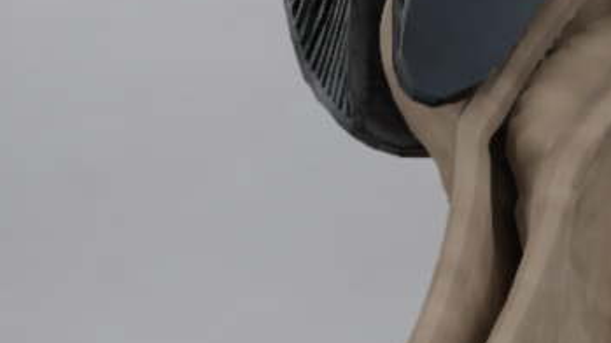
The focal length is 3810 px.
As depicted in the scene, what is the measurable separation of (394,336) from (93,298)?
0.189 ft

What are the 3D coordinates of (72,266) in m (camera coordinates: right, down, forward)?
(-0.043, 0.018, 0.710)

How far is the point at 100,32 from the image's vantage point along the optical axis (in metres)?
0.759

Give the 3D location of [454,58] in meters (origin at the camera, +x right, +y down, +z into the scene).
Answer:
(0.016, -0.012, 0.407)

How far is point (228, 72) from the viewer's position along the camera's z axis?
746 millimetres

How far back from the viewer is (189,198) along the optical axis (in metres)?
0.721

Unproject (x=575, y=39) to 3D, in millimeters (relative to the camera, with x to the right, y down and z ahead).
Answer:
(29, -14, 416)

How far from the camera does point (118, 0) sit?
2.512 feet

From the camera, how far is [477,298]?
0.393m

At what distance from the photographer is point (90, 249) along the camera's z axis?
0.713m

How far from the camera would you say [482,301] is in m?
0.394

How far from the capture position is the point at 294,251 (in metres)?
0.707

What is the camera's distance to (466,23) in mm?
407
